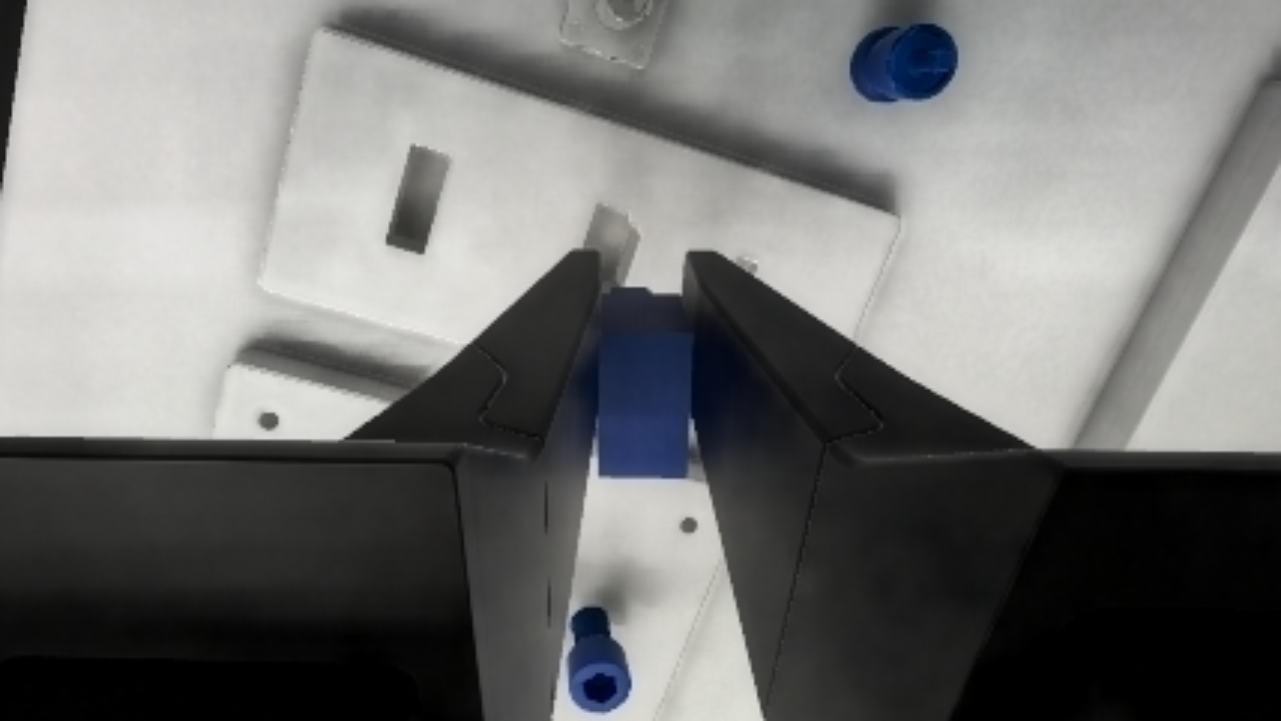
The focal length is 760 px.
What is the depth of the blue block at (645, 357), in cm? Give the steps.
Real size ≈ 2.7 cm
Opposite edges: (641, 477), (648, 287)
Apparent size = sqrt((648 - 641)^2 + (477 - 287)^2) = 190 px
Distance from the camera = focal length * real size / apparent size = 760 * 2.7 / 190 = 10.8 cm
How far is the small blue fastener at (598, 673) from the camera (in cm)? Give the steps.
Real size ≈ 2.1 cm
Opposite edges: (598, 607), (598, 712)
Apparent size = 712 - 607 = 105 px
Distance from the camera = focal length * real size / apparent size = 760 * 2.1 / 105 = 15.2 cm
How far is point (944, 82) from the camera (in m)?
0.14
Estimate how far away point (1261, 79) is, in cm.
15.6
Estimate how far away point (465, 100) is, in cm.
13.8
